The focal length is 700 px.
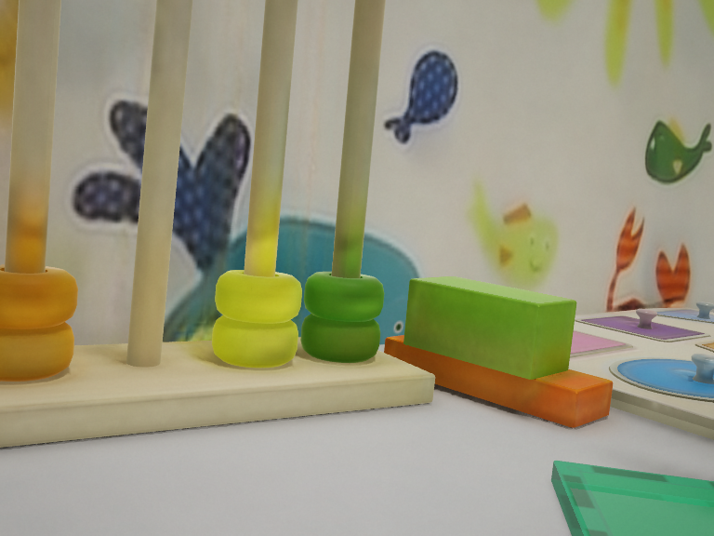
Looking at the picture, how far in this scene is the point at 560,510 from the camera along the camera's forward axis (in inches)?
6.80

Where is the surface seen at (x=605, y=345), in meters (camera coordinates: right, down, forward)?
(0.124, 0.039, 0.350)

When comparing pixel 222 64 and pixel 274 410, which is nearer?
pixel 274 410

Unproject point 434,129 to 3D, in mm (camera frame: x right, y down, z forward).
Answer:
(38, -67, 344)

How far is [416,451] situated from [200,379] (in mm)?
70

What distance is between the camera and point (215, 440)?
19.7 centimetres

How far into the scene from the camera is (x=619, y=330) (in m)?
0.400

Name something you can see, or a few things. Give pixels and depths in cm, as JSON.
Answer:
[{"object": "wooden bead rack", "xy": [166, 381], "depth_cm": 21.3}, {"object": "yellow bead", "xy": [284, 344], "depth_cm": 23.7}, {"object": "green block", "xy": [521, 334], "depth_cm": 24.6}, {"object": "green bead", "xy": [340, 299], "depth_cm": 24.8}]

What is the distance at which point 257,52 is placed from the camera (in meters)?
0.284

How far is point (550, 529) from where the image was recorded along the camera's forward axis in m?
0.162

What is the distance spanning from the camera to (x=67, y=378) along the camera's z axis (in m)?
0.207

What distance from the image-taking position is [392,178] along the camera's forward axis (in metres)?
0.335

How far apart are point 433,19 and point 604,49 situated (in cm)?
13.9

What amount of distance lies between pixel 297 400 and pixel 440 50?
196 millimetres

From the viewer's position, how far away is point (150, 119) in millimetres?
217

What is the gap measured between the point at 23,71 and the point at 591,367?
0.794ft

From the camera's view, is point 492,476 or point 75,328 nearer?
point 492,476
